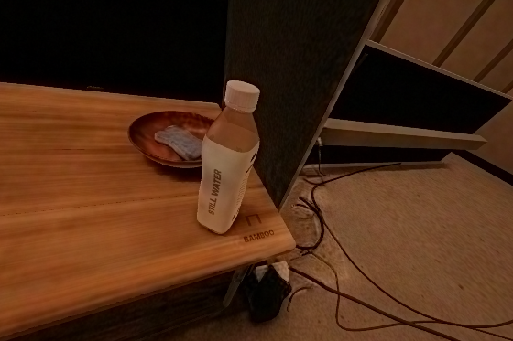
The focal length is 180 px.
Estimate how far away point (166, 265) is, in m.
0.231
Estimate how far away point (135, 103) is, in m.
0.519
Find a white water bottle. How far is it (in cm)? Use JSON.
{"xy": [225, 160], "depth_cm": 18.4}
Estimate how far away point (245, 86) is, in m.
0.164
